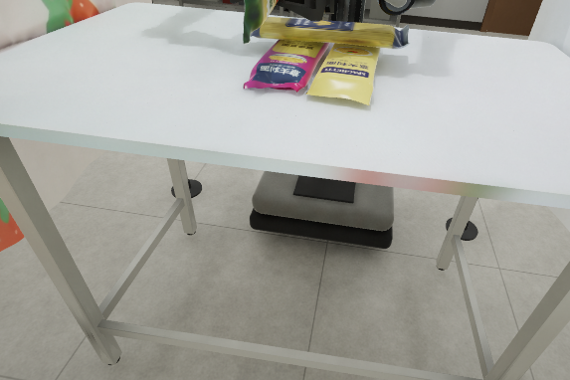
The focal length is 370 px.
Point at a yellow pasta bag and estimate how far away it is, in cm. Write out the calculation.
Location: (355, 78)
Edge pixels: (320, 67), (373, 76)
Size in pixels = √((373 - 320)² + (76 - 67)²) = 54 px
Actual size ≈ 8.5 cm
Distance = focal length · actual size / size in pixels = 370 · 8.5 / 54 = 58.2 cm
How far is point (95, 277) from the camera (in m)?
1.14
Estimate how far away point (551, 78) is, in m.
0.67
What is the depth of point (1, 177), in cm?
56.4
